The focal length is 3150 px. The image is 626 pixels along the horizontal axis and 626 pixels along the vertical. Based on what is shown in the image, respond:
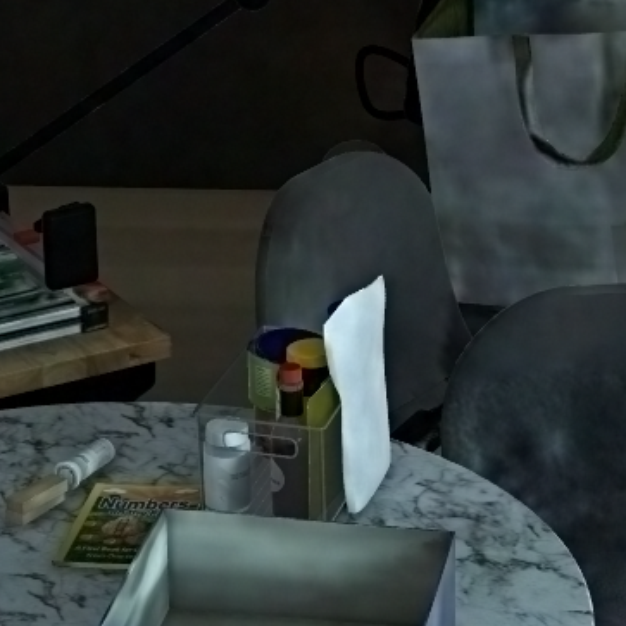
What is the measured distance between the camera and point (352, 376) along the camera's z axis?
344.5cm

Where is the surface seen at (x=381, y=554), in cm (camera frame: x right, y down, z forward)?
(7.0, 24.6, 321.3)

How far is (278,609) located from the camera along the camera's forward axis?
10.699 feet

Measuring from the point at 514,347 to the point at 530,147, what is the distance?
0.72m

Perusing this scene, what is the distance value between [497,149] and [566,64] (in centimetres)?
16.9

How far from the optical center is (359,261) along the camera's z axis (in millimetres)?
4387

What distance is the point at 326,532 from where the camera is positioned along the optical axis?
321.7 cm

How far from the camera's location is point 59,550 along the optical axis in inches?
133.81

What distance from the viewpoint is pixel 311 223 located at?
14.057 feet

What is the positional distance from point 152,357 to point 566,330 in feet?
1.74

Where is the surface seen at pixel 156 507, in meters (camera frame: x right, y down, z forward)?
(-0.173, 0.215, 3.485)

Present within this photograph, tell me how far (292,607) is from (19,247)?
1085mm

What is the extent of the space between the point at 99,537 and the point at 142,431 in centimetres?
28.3

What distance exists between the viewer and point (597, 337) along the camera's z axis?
3.93 m

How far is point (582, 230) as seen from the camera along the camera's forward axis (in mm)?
4622

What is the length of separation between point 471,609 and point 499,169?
1.43 m

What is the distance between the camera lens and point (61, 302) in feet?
13.23

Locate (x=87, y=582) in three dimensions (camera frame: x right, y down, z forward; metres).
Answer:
(-0.240, 0.285, 3.348)
